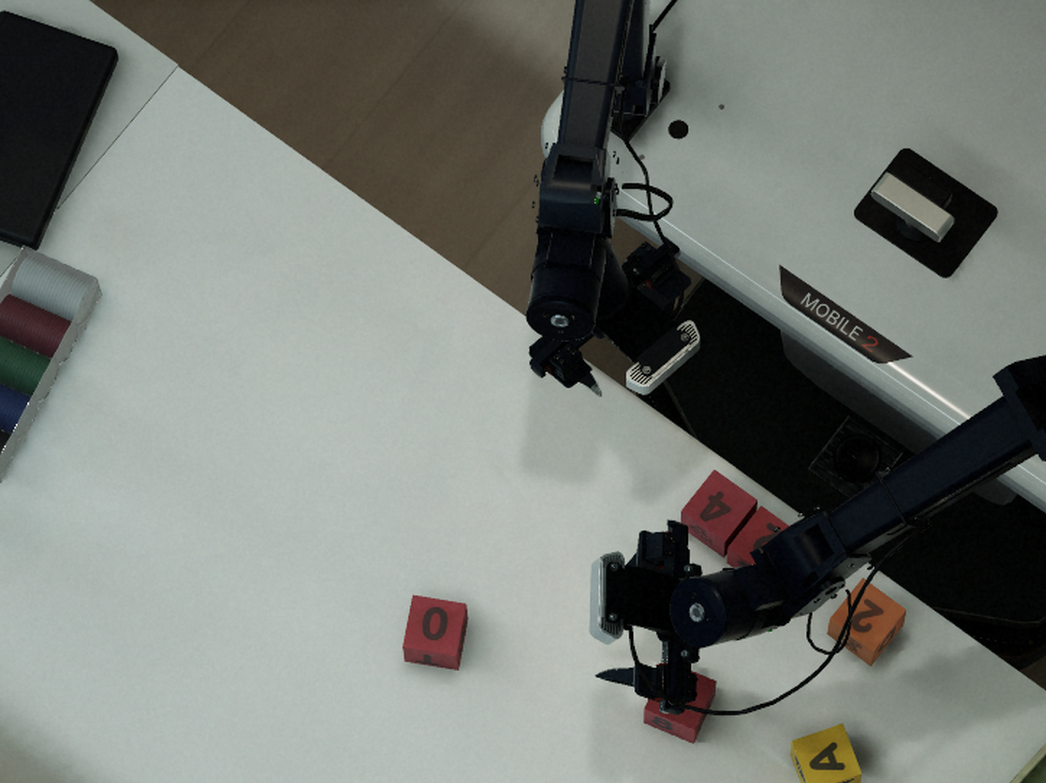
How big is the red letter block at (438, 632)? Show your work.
True size ≈ 5.3 cm
Edge pixels: (405, 627), (464, 637)
Size in the image = √((464 - 405)² + (637 - 627)²) = 60 px
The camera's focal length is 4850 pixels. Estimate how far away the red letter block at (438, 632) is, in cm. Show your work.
Depth = focal length · true size / size in the image = 4850 · 5.3 / 60 = 428.4 cm
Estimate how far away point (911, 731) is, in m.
4.352
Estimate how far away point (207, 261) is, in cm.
449.3
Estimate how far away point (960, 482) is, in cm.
402.3
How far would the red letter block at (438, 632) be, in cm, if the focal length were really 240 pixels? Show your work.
Depth = focal length · true size / size in the image = 240 · 5.3 / 60 = 21.2 cm
